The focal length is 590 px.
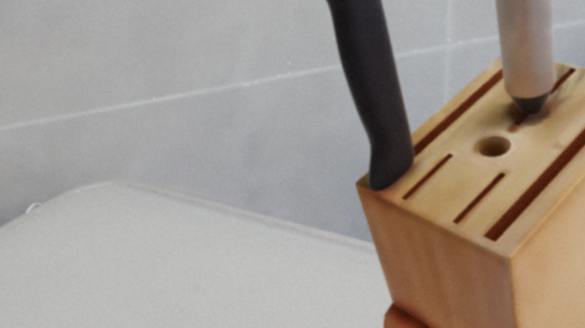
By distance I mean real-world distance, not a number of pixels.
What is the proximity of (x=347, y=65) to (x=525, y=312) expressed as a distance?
0.358 ft

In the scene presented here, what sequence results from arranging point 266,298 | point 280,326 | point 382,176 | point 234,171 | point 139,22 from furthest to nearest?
point 234,171 > point 139,22 > point 266,298 > point 280,326 > point 382,176

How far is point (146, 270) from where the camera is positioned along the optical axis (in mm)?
513

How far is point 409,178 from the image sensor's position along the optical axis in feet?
0.749

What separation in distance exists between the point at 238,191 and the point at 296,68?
6.91 inches

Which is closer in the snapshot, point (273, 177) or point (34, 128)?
point (34, 128)

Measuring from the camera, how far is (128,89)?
0.676 metres

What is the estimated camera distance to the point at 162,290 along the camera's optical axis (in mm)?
487

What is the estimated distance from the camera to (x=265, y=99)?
2.431ft

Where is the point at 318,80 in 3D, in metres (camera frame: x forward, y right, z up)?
(0.757, 0.034, 0.107)

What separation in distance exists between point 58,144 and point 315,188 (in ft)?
1.088

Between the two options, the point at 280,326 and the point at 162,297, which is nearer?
the point at 280,326

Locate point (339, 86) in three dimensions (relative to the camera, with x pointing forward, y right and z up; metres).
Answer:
(0.771, 0.061, 0.101)

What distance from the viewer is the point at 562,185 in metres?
0.202

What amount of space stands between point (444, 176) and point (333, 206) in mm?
621

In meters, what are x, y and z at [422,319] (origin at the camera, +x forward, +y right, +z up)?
(0.268, 0.060, -0.071)

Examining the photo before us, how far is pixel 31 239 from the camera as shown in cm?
57.2

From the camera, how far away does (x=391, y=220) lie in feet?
0.758

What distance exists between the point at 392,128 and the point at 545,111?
0.067 meters

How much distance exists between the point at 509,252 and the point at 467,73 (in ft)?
2.273

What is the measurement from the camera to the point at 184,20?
66.9 cm

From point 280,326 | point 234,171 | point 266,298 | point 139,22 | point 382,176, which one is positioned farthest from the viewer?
point 234,171
